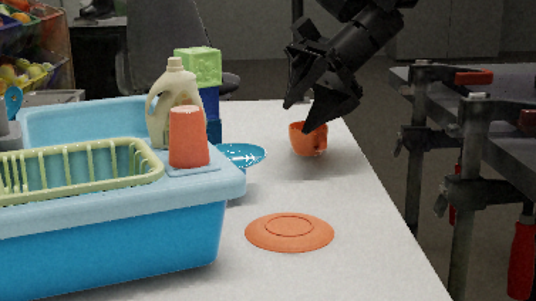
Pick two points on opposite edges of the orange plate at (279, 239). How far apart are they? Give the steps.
Real size ≈ 9.6 cm
Edge pixels: (244, 232), (334, 232)
Apparent size = 334 - 244 = 90 px
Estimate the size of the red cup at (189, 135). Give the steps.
Real size ≈ 6.1 cm
Edge pixels: (189, 105), (189, 168)
Apparent size = 168 - 105 = 63 px
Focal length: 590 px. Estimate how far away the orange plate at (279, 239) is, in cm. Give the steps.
Depth = focal length × real size / apparent size = 590 × 9.6 / 90 = 62.9 cm
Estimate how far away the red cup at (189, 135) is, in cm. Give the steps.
Depth = focal length × real size / apparent size = 590 × 6.1 / 63 = 57.1 cm
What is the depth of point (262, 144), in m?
0.959
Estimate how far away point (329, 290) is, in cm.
53.2
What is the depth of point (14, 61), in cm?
213.6
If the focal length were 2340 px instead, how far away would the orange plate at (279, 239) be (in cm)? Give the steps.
Depth = focal length × real size / apparent size = 2340 × 9.6 / 90 = 249.6 cm
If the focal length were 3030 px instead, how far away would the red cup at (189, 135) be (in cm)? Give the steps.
Depth = focal length × real size / apparent size = 3030 × 6.1 / 63 = 293.4 cm
